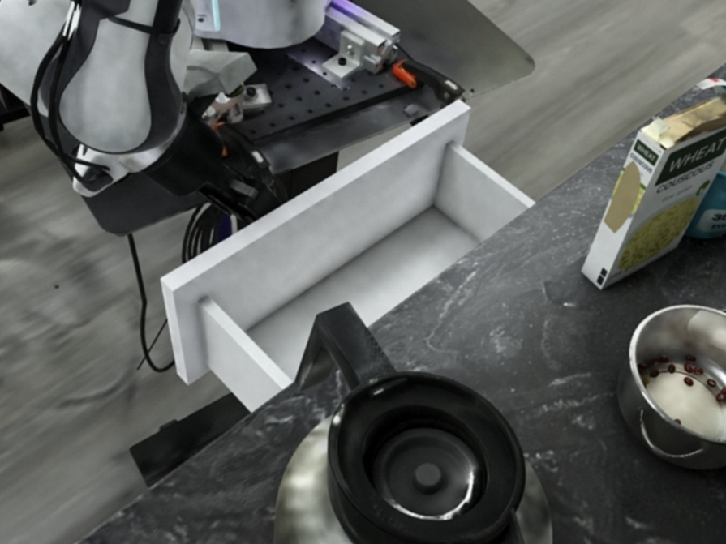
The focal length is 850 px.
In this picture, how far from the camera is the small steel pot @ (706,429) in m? 0.649m
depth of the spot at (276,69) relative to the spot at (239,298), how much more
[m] 0.199m
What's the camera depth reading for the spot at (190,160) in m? 0.780m
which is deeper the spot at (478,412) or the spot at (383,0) the spot at (383,0)
